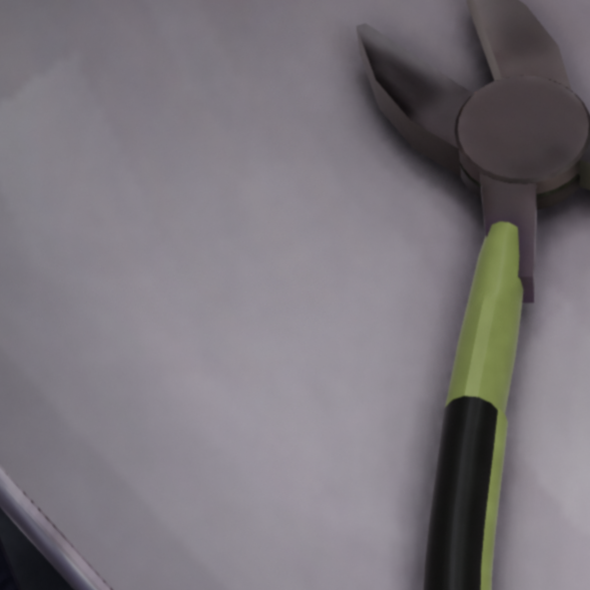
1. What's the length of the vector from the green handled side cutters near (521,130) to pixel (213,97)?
54 mm
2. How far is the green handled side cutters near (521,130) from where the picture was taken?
367 mm
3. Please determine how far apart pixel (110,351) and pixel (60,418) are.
13 mm
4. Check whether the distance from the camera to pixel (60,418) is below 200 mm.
no
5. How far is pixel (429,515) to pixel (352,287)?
41 mm
